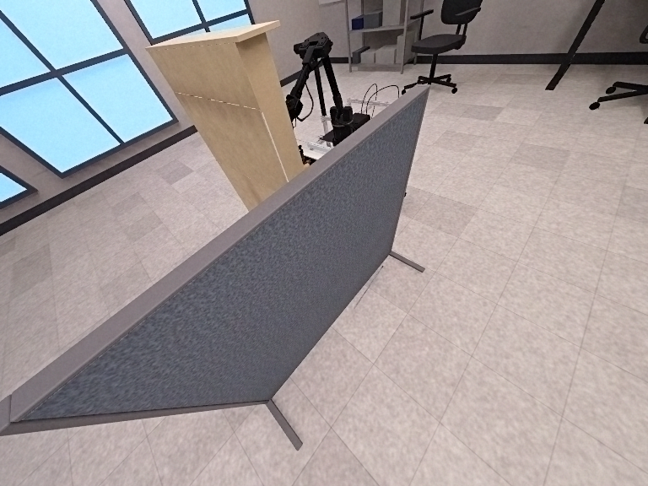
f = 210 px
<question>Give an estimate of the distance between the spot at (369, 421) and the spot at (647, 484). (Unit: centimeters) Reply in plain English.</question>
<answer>The estimated distance from the spot at (647, 484) to the spot at (369, 421) is 84.9cm.</answer>
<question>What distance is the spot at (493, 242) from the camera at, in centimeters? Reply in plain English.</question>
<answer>Seen from the camera, the spot at (493, 242) lies at a depth of 124.9cm.</answer>
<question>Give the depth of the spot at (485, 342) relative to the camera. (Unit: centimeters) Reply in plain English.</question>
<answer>Judging by eye, the spot at (485, 342) is 95.6cm from the camera.</answer>
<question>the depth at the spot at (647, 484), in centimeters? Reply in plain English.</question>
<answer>Relative to the camera, the spot at (647, 484) sits at a depth of 65.5cm.</answer>
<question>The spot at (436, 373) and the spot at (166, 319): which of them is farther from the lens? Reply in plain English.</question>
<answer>Seen from the camera, of the spot at (436, 373) and the spot at (166, 319) the further one is the spot at (436, 373).</answer>
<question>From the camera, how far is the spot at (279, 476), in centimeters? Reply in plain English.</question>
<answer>The spot at (279, 476) has a depth from the camera of 81.3cm.</answer>
